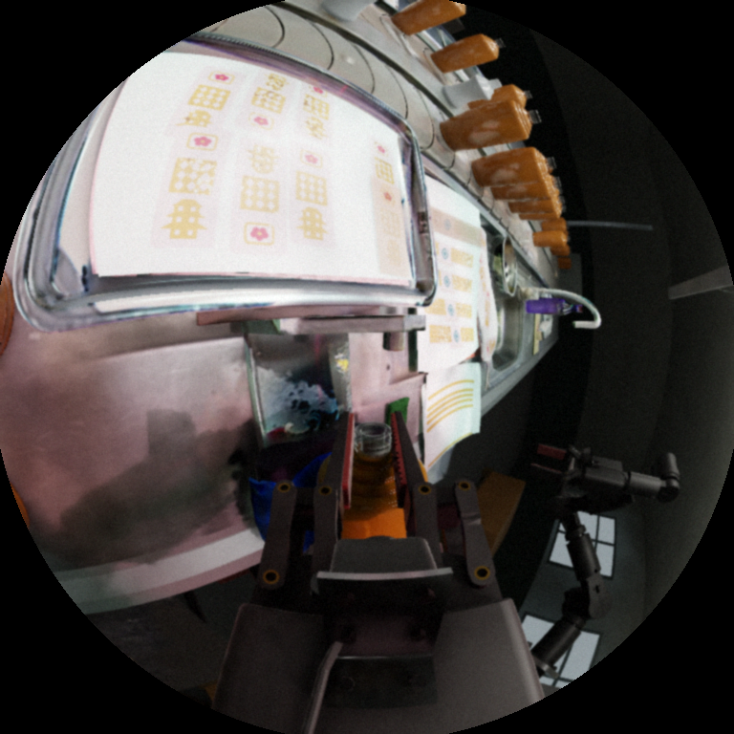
the white patterned sheet at x=473, y=232 further than 73 centimetres from cam
=> Nope
Depth-wise, the gold stripe sheet at x=463, y=384 or point x=94, y=276: which comes first?
=> Point x=94, y=276
Need depth of the purple bottle at x=559, y=310 from the camera.
=> 80.3 centimetres
Find the distance between point x=242, y=298 and the camera.
=> 12.9 centimetres
depth check: point x=541, y=309 beyond the steel bowl at x=507, y=248?
=> Yep
is the printed label sheet at x=250, y=141 more distant from the lens than the amber bottle at x=490, y=128
=> Nope
